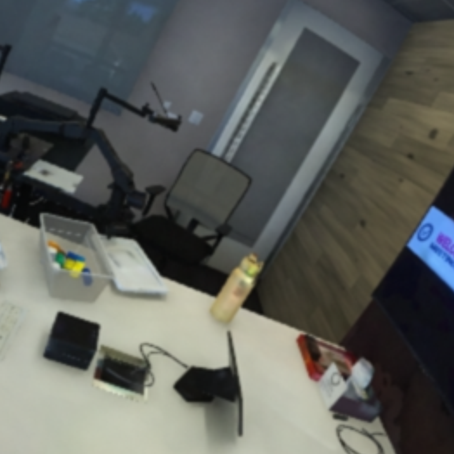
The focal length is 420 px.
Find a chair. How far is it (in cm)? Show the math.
Pixel: (205, 188)
Endpoints: (153, 185), (221, 238)
Apparent size = √((221 − 153)² + (238 − 185)²) = 86 px
Physical size ≈ 57.5 cm
Distance = focal length × physical size / apparent size = 420 × 57.5 / 86 = 280.8 cm
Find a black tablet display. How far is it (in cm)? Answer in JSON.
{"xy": [203, 383], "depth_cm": 110.8}
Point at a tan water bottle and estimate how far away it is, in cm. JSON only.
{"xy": [231, 293], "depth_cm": 146.0}
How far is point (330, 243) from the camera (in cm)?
294.8
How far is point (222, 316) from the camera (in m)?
1.496
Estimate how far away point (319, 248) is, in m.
3.068
